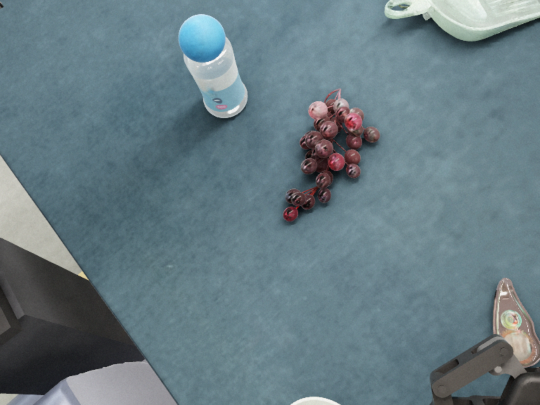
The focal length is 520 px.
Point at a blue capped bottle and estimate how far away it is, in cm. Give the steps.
Pixel: (228, 84)
Edge pixels: (199, 88), (238, 73)
Apparent size = √((238 − 199)² + (88 − 73)²) = 42 px
True size ≈ 5.1 cm
Depth = focal length × true size / apparent size = 520 × 5.1 / 42 = 63.1 cm
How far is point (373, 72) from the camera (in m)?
0.660
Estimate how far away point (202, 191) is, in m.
0.633
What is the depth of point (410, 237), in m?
0.575
